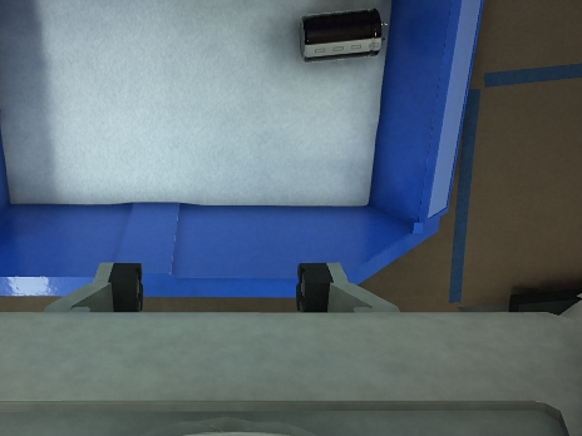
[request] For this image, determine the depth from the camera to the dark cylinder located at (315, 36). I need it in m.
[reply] 0.363
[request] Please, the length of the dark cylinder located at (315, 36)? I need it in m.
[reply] 0.049
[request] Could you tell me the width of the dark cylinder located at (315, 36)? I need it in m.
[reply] 0.028
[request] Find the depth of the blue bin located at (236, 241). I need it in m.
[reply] 0.384
